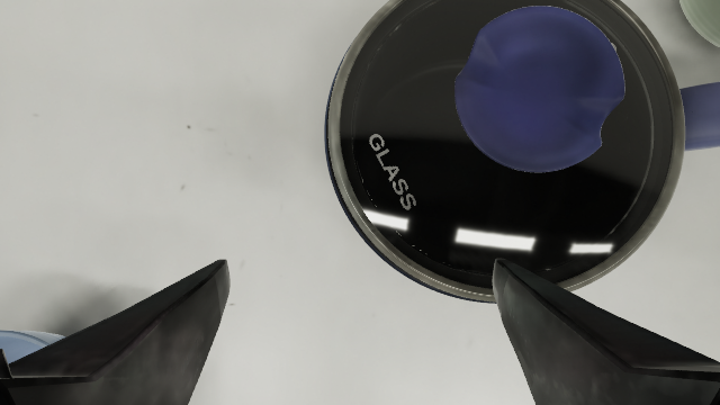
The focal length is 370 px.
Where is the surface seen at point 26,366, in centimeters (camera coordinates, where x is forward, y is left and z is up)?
(6.8, 6.0, -3.0)

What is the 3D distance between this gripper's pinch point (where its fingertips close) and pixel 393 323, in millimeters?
155

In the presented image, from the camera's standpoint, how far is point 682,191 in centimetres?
26.1

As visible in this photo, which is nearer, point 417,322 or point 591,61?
point 591,61

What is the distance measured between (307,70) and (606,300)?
0.889ft

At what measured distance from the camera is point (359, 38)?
0.19 m

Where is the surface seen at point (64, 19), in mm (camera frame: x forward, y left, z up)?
(300, 237, 147)

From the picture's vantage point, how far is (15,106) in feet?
0.97

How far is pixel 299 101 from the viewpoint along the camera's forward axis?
0.929ft

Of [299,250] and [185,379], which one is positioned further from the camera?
[299,250]

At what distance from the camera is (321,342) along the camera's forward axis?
26.7cm

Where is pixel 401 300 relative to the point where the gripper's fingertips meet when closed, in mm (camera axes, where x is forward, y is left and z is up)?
(141, -29, -47)

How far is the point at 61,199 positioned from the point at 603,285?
40.4 centimetres

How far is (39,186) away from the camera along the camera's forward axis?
11.39 inches

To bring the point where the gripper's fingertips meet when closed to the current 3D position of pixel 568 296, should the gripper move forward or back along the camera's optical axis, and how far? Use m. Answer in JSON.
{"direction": "back", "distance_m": 0.031}

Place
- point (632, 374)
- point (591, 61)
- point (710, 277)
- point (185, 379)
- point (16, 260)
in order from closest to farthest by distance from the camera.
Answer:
point (632, 374) < point (185, 379) < point (591, 61) < point (710, 277) < point (16, 260)

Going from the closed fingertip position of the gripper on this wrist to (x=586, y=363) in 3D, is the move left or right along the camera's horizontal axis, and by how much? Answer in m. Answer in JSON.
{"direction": "right", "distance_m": 0.047}

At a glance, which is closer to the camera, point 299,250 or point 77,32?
point 299,250

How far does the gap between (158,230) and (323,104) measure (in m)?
0.16

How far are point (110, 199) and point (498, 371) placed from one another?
31.1 centimetres

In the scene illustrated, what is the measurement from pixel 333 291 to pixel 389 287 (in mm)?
41

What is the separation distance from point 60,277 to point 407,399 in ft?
0.90

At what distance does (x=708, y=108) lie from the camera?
189 mm

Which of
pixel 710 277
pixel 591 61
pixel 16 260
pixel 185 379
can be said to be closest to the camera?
pixel 185 379

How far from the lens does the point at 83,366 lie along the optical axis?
0.07 m

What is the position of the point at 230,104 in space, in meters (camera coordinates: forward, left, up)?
(0.286, 0.099, 0.075)

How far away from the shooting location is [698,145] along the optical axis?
19.5 cm
